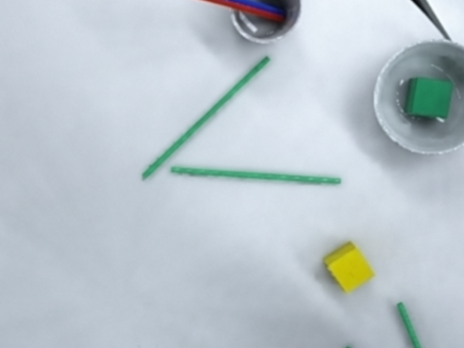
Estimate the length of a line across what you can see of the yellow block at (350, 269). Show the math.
True size ~ 6.4 cm
Edges: (337, 248), (360, 285)
Size in the image = sqrt((360 - 337)**2 + (285 - 248)**2) = 44 px
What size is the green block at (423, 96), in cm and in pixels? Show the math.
True size ~ 6.1 cm
Edges: (406, 94), (450, 100)
Size in the image = sqrt((450 - 406)**2 + (100 - 94)**2) = 44 px
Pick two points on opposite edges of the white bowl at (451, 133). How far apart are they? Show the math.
True size ~ 15.2 cm
Edges: (433, 39), (433, 154)
Size in the image = 154 - 39 = 115 px
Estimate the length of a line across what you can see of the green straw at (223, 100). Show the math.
True size ~ 24.6 cm
Edges: (144, 176), (269, 57)
Size in the image = sqrt((269 - 144)**2 + (176 - 57)**2) = 173 px
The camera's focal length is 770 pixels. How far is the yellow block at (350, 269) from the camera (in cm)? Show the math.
Depth = focal length * true size / size in the image = 770 * 6.4 / 44 = 112.0 cm
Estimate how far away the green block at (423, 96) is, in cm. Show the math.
Depth = focal length * true size / size in the image = 770 * 6.1 / 44 = 106.8 cm
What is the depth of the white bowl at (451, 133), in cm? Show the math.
Depth = focal length * true size / size in the image = 770 * 15.2 / 115 = 101.8 cm
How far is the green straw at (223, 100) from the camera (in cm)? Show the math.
Depth = focal length * true size / size in the image = 770 * 24.6 / 173 = 109.5 cm
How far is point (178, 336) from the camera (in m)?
1.15
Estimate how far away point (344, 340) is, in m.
1.14
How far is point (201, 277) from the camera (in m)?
1.14
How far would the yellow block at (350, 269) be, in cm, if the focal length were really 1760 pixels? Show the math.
Depth = focal length * true size / size in the image = 1760 * 6.4 / 44 = 256.0 cm
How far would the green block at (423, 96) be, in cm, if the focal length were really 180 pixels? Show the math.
Depth = focal length * true size / size in the image = 180 * 6.1 / 44 = 25.0 cm
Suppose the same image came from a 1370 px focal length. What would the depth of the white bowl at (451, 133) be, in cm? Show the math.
Depth = focal length * true size / size in the image = 1370 * 15.2 / 115 = 181.1 cm
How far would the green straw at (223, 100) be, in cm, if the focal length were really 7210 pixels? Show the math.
Depth = focal length * true size / size in the image = 7210 * 24.6 / 173 = 1025.2 cm
